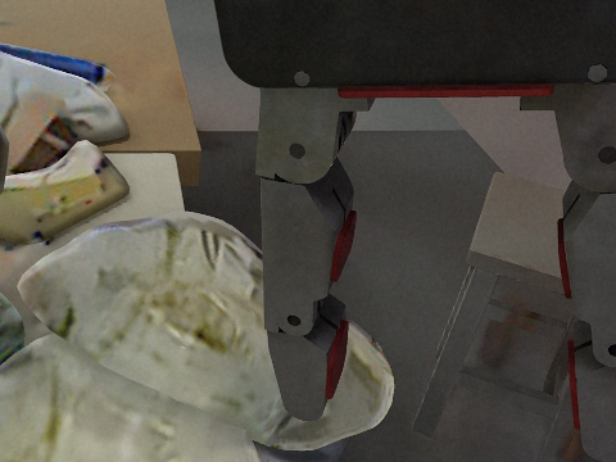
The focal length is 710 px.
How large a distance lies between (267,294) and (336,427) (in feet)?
0.519

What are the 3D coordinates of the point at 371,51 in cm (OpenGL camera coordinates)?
(2.0, 5.6, -22.1)

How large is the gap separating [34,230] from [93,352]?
201mm

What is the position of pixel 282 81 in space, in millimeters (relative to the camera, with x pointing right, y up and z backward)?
(-8, 50, -234)

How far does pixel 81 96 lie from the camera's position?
61.5 cm

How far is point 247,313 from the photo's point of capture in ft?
1.285

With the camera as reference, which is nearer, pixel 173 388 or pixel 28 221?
pixel 173 388

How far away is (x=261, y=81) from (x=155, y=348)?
122mm

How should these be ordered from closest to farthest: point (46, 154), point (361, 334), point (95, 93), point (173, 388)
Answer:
point (173, 388) → point (361, 334) → point (46, 154) → point (95, 93)

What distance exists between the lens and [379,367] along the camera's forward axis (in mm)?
486

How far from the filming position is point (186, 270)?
1.351 ft

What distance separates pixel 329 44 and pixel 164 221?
0.941 feet

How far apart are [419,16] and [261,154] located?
0.075m

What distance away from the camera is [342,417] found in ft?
1.363

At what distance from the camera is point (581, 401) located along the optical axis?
0.272m

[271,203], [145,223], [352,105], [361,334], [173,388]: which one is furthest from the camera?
[361,334]

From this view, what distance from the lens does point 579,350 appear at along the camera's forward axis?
27.9 cm

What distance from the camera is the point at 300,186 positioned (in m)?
0.255

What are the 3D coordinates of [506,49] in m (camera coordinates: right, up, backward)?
(0.058, 0.053, -0.209)

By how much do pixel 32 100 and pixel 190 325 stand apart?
1.164 feet

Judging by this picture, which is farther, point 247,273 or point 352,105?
point 247,273

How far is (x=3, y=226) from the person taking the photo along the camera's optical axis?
0.472m

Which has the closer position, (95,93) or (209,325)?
(209,325)
